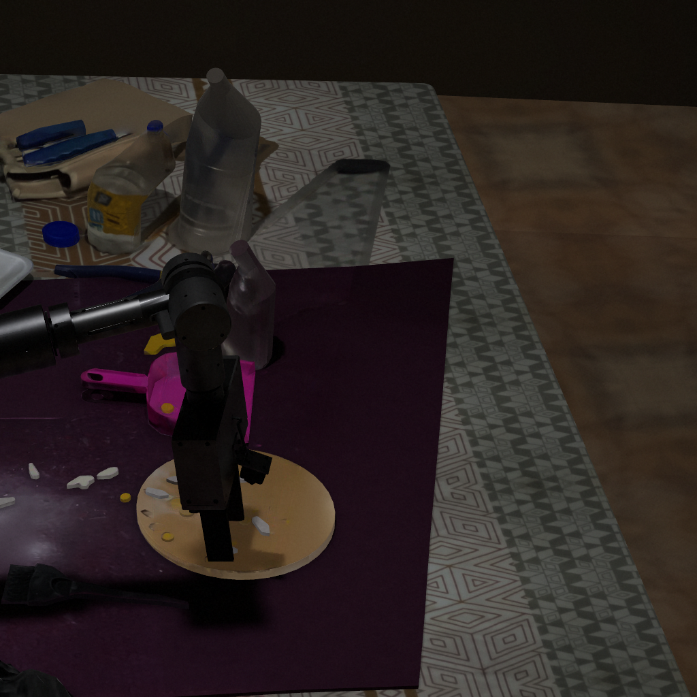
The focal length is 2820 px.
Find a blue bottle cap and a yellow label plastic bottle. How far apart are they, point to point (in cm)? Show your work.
Blue bottle cap: pixel (64, 231), depth ≈ 335.4 cm
Yellow label plastic bottle: pixel (120, 188), depth ≈ 331.3 cm
Gap in the image plane ≈ 8.5 cm
Depth gap = 335.4 − 331.3 = 4.1 cm
Total distance = √(gap in the image plane² + depth gap²) = √(8.5² + 4.1²) = 9.4 cm
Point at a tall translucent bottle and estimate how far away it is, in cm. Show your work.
Pixel: (207, 169)
Edge pixels: (183, 167), (254, 174)
Size in the image = √((254 − 183)² + (174 − 167)²) = 71 px
Physical size ≈ 8.6 cm
Depth = focal length × physical size / size in the image = 2820 × 8.6 / 71 = 341.6 cm
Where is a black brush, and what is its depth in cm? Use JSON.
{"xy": [45, 591], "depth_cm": 279.4}
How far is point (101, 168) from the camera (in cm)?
334.3
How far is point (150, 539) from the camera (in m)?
2.88
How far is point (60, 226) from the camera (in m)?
3.36
